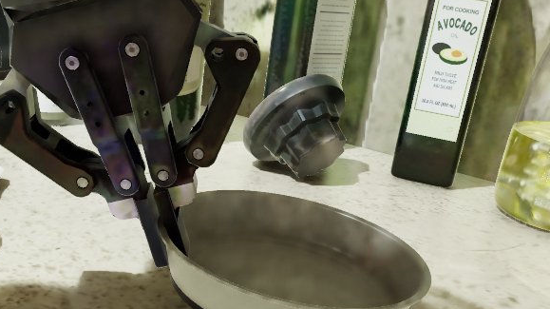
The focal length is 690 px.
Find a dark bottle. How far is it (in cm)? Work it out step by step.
Position in the image: (454, 80)
Edge pixels: (411, 75), (476, 91)
Span in the image = √((476 − 411)² + (91 − 75)²) = 67 px
Physical span ≈ 5.3 cm
Distance from the camera = focal length × physical span / span in the image = 690 × 5.3 / 67 = 54.6 cm
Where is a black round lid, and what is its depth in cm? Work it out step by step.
Position in the image: (313, 100)
Edge pixels: (269, 160), (341, 87)
Span in the image = √((341 − 269)² + (160 − 87)²) = 103 px
Physical span ≈ 8.7 cm
Distance from the camera = focal length × physical span / span in the image = 690 × 8.7 / 103 = 58.3 cm
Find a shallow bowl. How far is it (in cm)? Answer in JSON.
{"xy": [341, 285], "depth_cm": 35.3}
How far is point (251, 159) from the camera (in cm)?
59.8
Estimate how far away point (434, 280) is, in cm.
42.0
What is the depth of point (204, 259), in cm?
35.1
